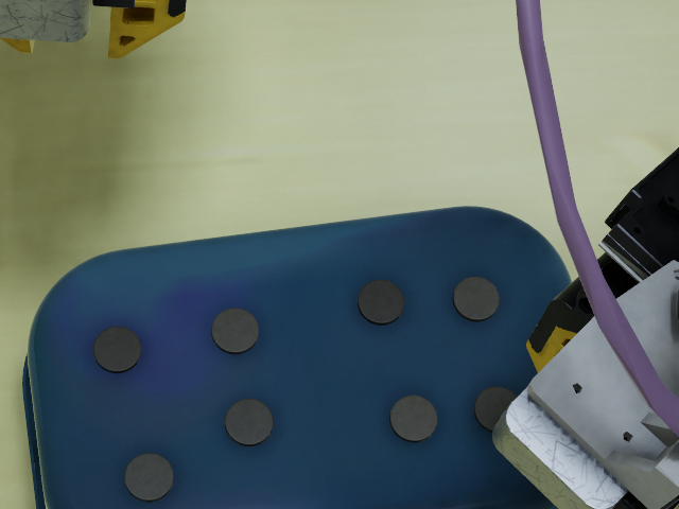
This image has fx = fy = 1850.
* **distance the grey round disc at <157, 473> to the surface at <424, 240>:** 0.149 m
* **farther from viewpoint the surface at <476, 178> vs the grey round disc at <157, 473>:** the surface at <476, 178>
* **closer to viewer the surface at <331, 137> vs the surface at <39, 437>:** the surface at <39, 437>
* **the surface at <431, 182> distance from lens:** 0.865 m
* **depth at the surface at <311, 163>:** 0.863 m
